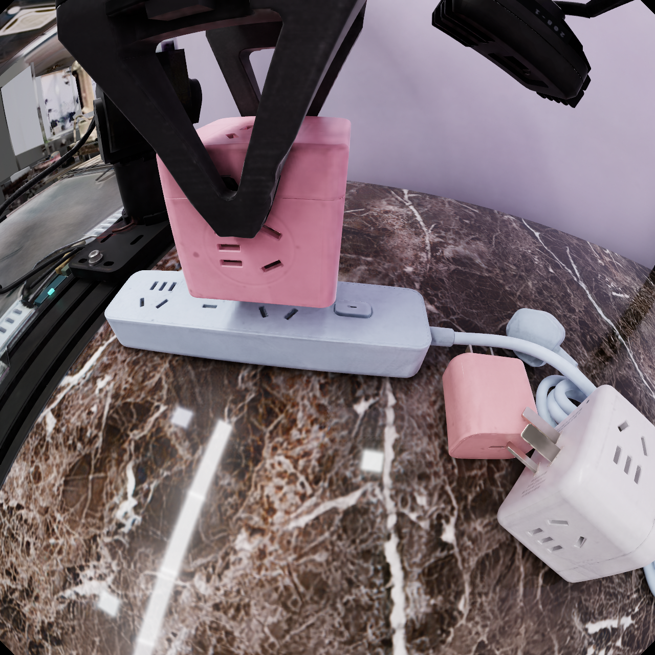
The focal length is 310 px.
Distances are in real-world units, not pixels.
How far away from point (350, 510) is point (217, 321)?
0.102 metres

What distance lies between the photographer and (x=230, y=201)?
7.5cm

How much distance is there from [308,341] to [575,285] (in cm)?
27.5

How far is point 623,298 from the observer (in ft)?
0.771

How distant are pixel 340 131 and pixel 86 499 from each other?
7.19 inches

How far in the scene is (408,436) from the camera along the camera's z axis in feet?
0.443

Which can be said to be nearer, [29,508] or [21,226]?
[29,508]

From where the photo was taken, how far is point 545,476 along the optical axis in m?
0.084

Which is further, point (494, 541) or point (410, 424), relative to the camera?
point (410, 424)

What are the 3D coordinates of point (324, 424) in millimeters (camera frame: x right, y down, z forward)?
(-1, 44, 138)

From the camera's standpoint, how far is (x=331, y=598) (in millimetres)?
84

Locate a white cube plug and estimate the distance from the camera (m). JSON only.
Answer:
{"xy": [580, 529], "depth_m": 0.063}

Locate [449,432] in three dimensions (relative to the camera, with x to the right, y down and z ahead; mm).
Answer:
(54, 46, 125)

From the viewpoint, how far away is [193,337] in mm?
143

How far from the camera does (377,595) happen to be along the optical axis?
0.279 ft

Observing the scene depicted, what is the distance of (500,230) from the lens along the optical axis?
0.301m

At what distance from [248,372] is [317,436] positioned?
49 millimetres

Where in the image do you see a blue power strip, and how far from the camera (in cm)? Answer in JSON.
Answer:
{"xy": [150, 310], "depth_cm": 14.4}
